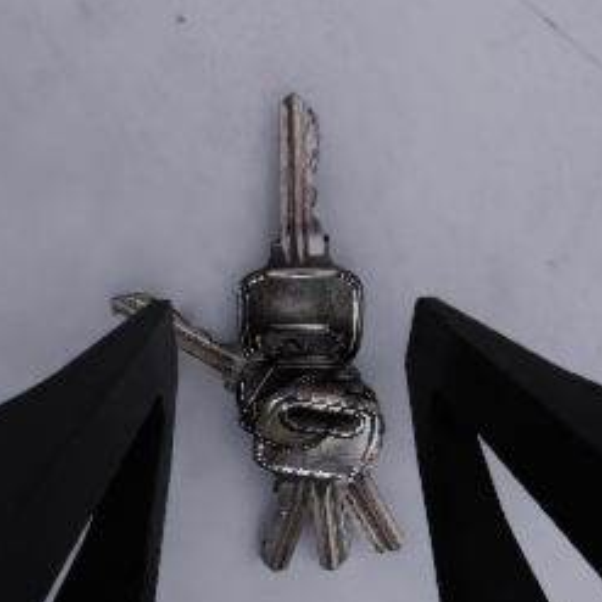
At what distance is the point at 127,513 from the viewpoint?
0.070m

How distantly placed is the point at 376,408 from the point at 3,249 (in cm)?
8.1

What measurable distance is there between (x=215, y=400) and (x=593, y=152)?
0.314ft

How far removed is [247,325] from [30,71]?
66 mm

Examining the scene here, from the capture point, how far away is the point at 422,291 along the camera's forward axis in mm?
115

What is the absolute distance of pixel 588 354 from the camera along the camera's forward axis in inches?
4.85

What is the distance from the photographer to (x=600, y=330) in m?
0.122

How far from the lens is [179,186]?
0.105 meters

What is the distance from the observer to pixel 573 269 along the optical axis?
117mm

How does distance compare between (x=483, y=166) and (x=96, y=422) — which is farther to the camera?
(x=483, y=166)

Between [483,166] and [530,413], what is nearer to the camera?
[530,413]

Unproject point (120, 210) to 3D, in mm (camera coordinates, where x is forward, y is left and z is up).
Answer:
(106, 35, 17)

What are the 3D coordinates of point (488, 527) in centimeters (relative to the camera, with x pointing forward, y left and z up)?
(7.1, -2.5, -3.1)

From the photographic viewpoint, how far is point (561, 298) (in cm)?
11.8

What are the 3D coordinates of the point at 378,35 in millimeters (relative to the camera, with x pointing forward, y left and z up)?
(100, -16, 50)

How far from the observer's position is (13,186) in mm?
103

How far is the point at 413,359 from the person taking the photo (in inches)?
3.52

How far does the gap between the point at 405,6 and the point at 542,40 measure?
3.0 centimetres

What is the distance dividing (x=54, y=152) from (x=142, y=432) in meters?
0.059
